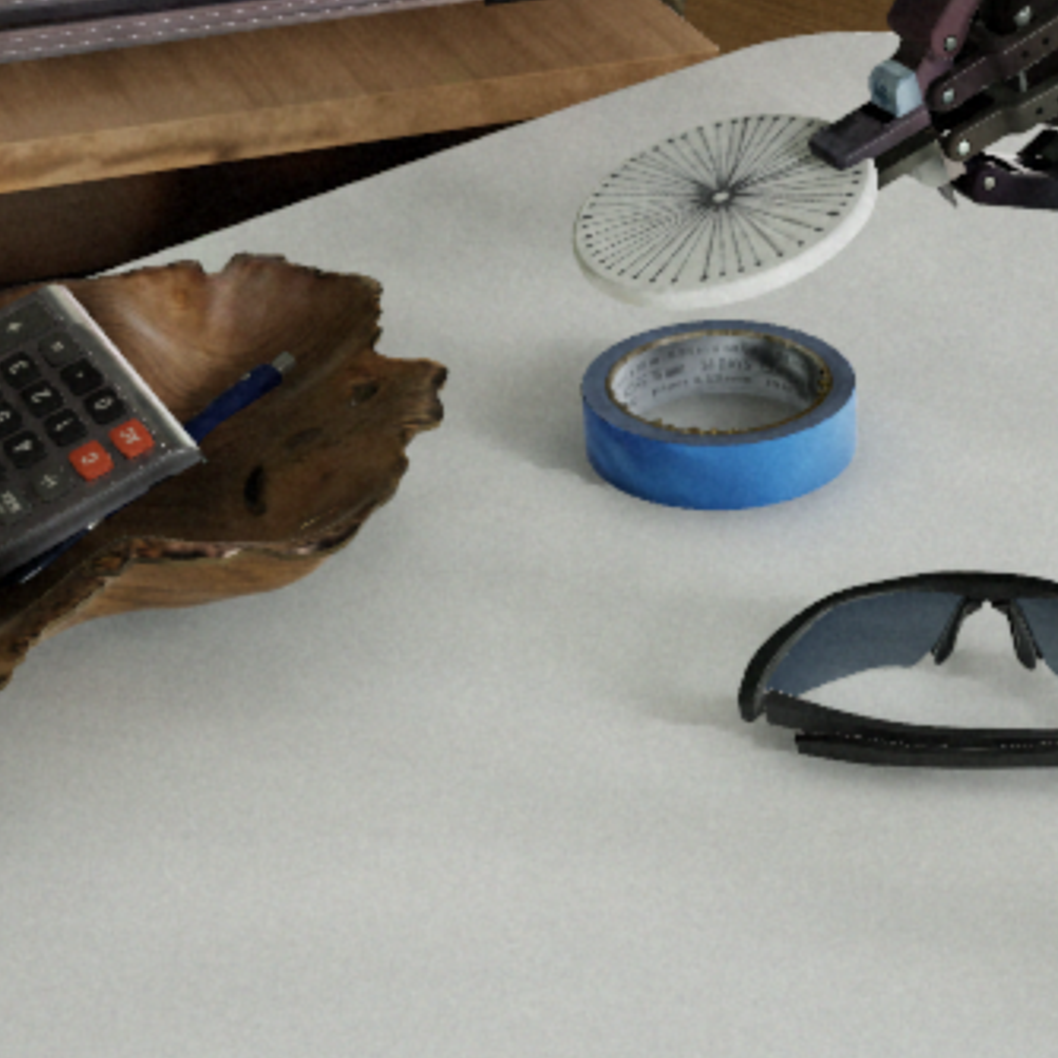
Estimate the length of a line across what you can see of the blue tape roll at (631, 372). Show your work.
True size ≈ 9.2 cm
Opposite edges: (583, 414), (855, 414)
Apparent size = 855 − 583 = 272 px
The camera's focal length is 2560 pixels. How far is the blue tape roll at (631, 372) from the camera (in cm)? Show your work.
Distance from the camera = focal length × true size / apparent size = 2560 × 9.2 / 272 = 86.6 cm
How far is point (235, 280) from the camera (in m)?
0.901
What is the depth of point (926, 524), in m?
0.854
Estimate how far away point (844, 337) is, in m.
0.972
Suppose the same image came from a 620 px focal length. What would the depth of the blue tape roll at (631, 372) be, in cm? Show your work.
Distance from the camera = focal length × true size / apparent size = 620 × 9.2 / 272 = 21.0 cm
